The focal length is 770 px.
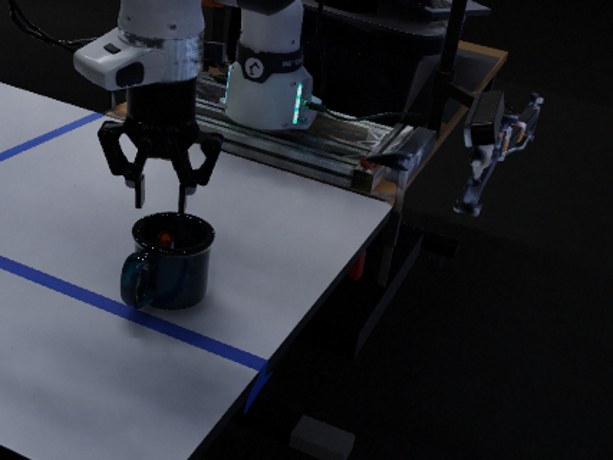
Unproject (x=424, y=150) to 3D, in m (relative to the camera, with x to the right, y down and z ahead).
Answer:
(0.224, -0.151, 1.458)

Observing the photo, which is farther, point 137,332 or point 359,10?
point 359,10

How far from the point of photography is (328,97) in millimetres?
1660

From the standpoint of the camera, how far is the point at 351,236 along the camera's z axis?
122.6 cm

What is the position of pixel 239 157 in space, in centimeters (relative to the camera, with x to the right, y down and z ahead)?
(-12.5, -13.4, 143.1)

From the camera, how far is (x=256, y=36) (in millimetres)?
1358

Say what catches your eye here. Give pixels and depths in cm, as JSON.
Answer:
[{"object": "dark teal cup", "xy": [174, 283], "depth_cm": 96.9}]

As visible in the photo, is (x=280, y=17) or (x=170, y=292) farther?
(x=280, y=17)

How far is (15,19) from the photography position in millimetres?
881

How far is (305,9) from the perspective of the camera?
1.547 m

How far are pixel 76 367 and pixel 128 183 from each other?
0.218 metres

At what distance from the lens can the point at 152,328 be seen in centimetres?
95.8

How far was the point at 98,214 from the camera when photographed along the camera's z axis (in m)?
1.182

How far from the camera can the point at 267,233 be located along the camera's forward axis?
119.9 centimetres

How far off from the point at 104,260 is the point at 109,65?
1.265 ft

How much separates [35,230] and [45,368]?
1.013ft

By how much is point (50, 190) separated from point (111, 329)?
0.377 meters

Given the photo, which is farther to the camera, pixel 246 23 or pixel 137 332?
pixel 246 23
